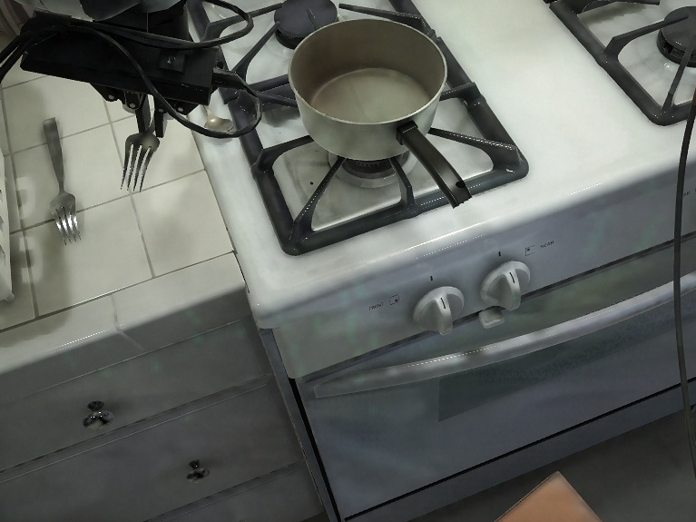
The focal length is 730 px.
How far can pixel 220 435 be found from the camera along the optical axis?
935mm

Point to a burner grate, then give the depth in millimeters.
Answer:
(293, 232), 693 millimeters

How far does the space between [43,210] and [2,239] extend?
0.069 m

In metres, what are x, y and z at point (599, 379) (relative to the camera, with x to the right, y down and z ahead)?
(0.372, 0.175, 1.083)

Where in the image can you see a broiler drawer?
(442, 491)

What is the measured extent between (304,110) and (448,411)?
0.471 meters

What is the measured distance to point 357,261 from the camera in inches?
27.08

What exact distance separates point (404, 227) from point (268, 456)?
490 mm

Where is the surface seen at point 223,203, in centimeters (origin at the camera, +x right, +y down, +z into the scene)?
(-12.6, -5.8, 74.3)

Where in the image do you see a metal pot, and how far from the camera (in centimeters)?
(388, 108), 76.2 centimeters

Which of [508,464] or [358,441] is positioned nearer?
[358,441]

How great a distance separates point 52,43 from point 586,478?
51.74 inches

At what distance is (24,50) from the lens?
0.475 meters

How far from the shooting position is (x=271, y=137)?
2.704 feet

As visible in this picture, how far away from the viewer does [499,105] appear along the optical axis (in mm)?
794

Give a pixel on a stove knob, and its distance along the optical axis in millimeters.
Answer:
(437, 300), 707 millimeters

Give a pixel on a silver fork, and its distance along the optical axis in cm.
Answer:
(142, 137), 66.9 cm

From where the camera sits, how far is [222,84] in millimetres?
517

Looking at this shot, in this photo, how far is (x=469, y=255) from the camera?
28.10 inches

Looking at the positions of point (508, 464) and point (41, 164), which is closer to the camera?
point (41, 164)

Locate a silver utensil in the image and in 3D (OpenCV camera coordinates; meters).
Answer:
[51,128], at (-0.326, -0.145, 0.803)

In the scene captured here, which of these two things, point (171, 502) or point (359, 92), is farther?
point (171, 502)

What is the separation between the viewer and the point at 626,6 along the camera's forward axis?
35.95 inches
